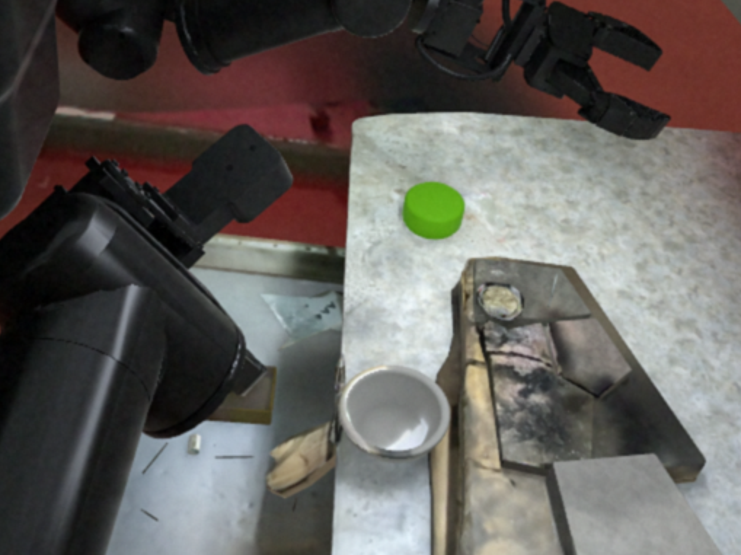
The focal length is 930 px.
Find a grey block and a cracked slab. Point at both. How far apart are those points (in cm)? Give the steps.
Grey block: at (599, 514), depth ≈ 68.5 cm
Cracked slab: at (529, 442), depth ≈ 73.5 cm
Offset in the image plane ≈ 6.3 cm
Depth offset = 73.5 - 68.5 = 5.0 cm
Distance = sqrt(offset in the image plane^2 + depth offset^2) = sqrt(6.3^2 + 5.0^2) = 8.0 cm
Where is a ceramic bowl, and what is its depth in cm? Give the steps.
Pixel: (379, 423)
Edge pixels: (339, 414), (449, 414)
Size in pixels = 449 - 339 = 110 px
Real size ≈ 8.8 cm
Distance = focal length * real size / size in pixels = 930 * 8.8 / 110 = 74.4 cm
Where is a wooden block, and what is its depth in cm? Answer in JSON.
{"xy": [299, 468], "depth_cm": 78.8}
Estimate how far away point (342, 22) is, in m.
0.875
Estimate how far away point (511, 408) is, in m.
0.755
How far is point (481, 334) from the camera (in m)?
0.806
